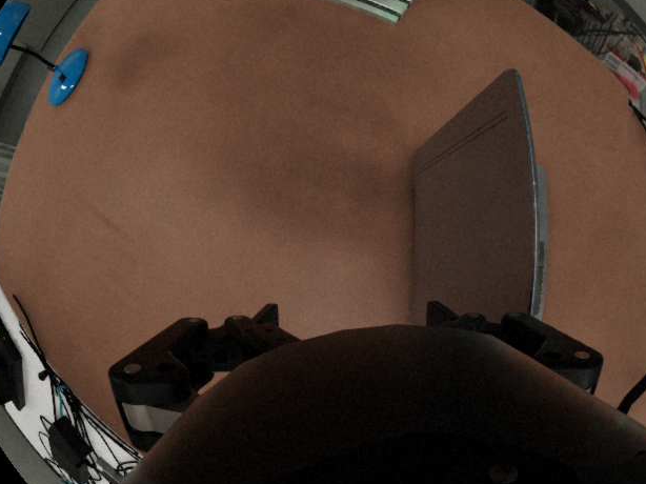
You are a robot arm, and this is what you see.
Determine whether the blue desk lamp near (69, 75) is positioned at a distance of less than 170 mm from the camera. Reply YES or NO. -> NO.
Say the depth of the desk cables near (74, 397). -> Approx. 393 mm.
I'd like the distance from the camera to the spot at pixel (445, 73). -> Approx. 326 mm.
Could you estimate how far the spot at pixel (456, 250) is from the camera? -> Approx. 214 mm.
